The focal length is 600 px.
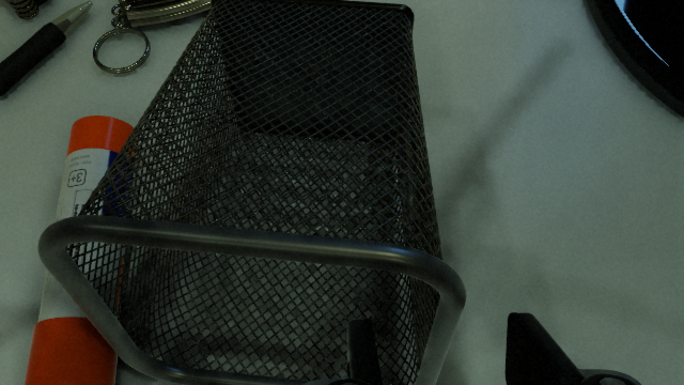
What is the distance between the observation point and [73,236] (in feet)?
0.43

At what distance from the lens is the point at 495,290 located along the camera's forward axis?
0.23 meters

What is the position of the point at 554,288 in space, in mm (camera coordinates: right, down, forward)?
(79, 36, 225)

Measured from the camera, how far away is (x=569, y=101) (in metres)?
0.26

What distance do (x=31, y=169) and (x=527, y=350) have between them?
0.21 meters

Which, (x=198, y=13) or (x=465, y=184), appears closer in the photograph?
(x=465, y=184)

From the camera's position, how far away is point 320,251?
127 millimetres

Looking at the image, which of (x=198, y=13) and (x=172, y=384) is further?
(x=198, y=13)

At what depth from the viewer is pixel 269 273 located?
0.23 metres

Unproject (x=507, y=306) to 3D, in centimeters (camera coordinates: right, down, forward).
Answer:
(6.1, 4.2, 22.2)

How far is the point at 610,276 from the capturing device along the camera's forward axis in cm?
22.7

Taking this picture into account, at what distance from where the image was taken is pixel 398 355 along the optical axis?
0.704 ft

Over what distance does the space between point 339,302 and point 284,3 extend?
10.7cm

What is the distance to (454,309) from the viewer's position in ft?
0.46

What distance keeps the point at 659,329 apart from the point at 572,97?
103mm

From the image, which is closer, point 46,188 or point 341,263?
point 341,263

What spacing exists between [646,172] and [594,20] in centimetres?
8.0
